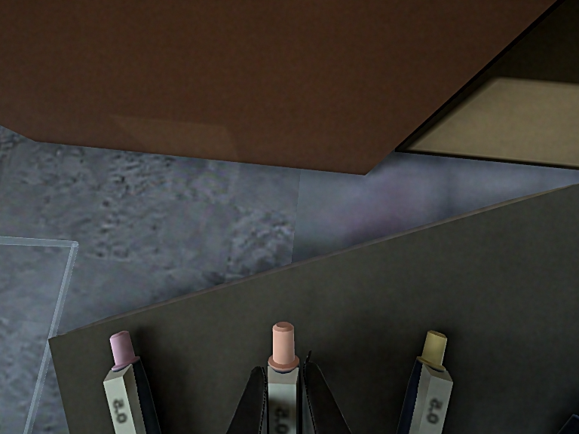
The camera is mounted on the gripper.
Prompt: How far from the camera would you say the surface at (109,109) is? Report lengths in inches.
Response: about 4.2 in

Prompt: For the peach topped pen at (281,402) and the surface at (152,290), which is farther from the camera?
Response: the surface at (152,290)

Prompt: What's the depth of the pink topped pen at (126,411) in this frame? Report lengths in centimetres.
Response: about 9.0 cm

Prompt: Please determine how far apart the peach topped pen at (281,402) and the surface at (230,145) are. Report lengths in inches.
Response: about 4.0 in

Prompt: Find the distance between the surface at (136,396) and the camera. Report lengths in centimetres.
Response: about 9.3 cm

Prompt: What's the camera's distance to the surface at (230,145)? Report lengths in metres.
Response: about 0.131 m

